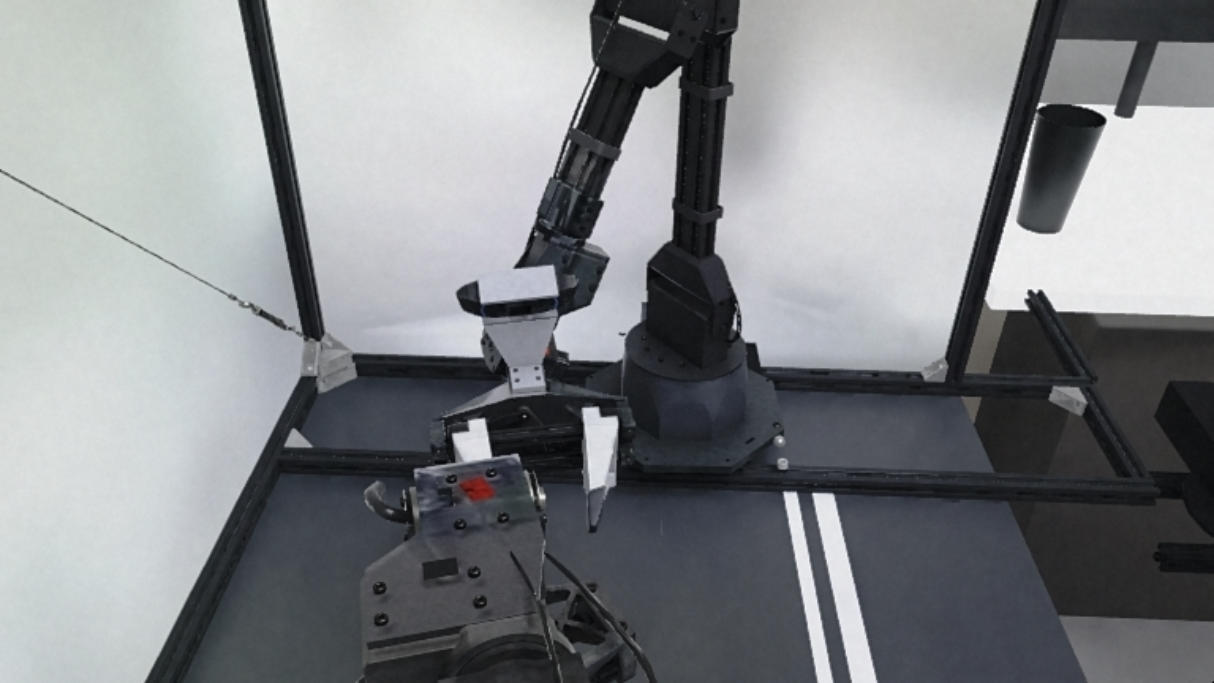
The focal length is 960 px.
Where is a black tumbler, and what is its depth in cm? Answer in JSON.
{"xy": [1059, 158], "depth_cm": 133.3}
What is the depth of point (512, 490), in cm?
37.7
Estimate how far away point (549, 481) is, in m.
0.97
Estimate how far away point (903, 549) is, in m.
0.90
